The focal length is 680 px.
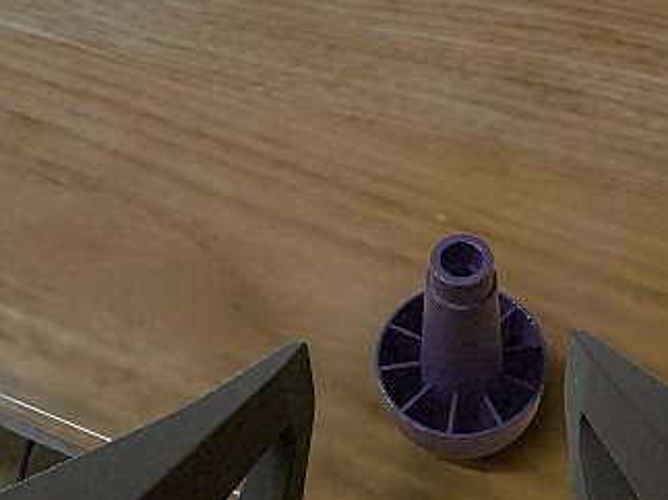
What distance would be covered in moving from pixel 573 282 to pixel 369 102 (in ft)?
0.28

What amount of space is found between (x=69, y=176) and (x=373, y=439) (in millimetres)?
117

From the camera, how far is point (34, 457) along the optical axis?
1.13m

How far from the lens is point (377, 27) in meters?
0.23

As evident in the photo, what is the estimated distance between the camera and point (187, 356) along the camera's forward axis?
167 mm

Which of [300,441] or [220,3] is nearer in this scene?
[300,441]

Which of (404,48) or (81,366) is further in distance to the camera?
(404,48)

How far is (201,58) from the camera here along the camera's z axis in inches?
9.10

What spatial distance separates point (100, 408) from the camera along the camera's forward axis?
162mm

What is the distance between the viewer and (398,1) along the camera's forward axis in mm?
237

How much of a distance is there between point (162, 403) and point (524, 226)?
98mm

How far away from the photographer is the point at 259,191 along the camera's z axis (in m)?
0.19

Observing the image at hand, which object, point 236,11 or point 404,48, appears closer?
point 404,48

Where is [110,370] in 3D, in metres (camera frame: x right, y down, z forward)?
(-0.050, 0.028, 0.168)

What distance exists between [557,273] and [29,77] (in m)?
0.17

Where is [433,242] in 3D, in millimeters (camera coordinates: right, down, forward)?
(26, -2, 175)

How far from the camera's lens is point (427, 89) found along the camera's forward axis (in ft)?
0.69
